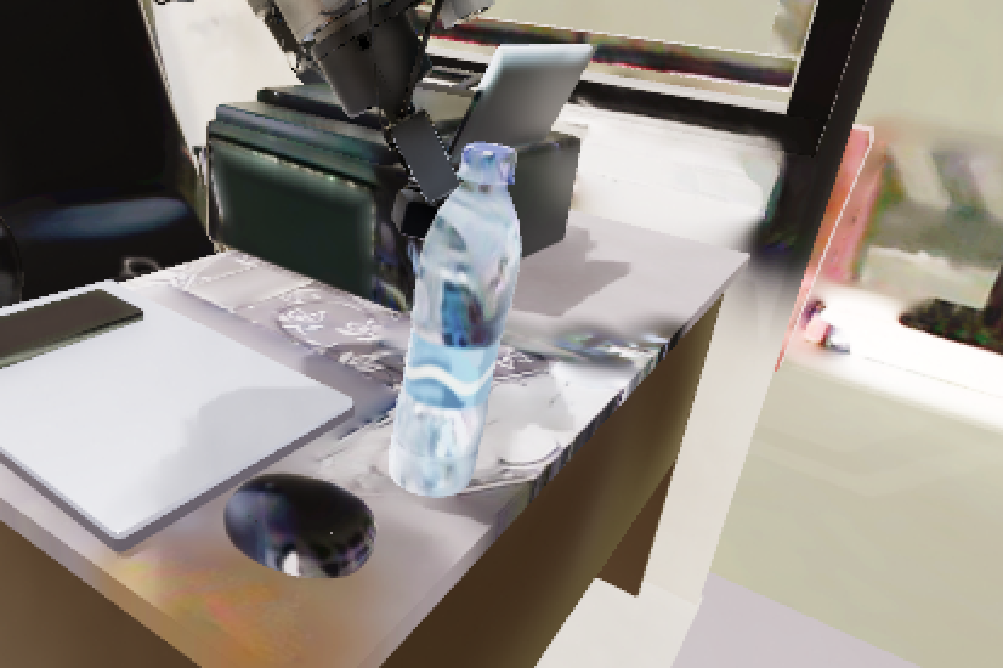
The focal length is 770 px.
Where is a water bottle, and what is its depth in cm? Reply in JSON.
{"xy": [467, 270], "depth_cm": 45.1}
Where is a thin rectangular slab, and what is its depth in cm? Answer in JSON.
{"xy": [59, 414], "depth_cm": 54.4}
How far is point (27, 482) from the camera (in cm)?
49.3
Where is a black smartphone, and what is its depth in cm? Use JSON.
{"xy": [25, 329], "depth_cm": 63.8}
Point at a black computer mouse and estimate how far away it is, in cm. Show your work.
Position in the image: (290, 504)
Edge pixels: (226, 506), (376, 544)
Apparent size = sqrt((376 - 226)^2 + (544 - 506)^2) = 155 px
Actual size: about 9.2 cm
Depth = focal length * actual size / apparent size = 770 * 9.2 / 155 = 45.7 cm
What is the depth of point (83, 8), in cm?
151.8
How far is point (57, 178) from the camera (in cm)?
141.3
